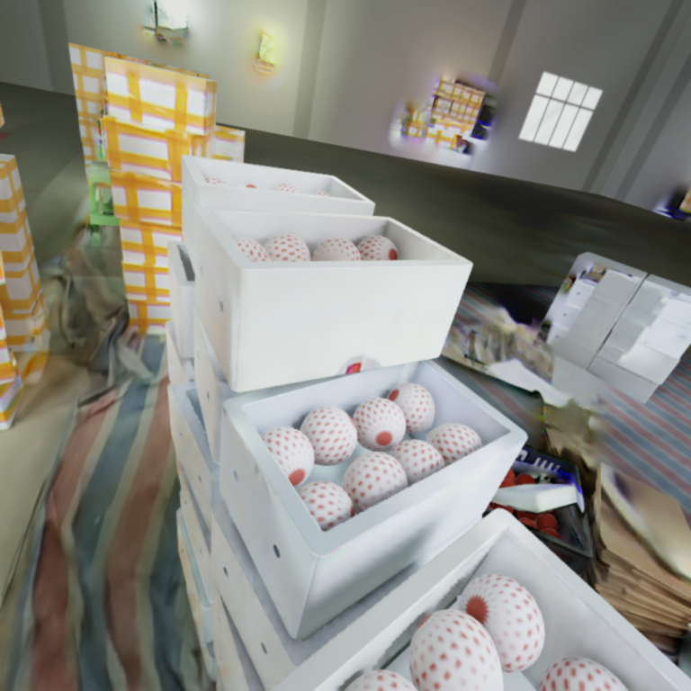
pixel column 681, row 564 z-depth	1149 mm
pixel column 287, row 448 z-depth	451 mm
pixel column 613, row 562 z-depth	1144 mm
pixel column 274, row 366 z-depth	476 mm
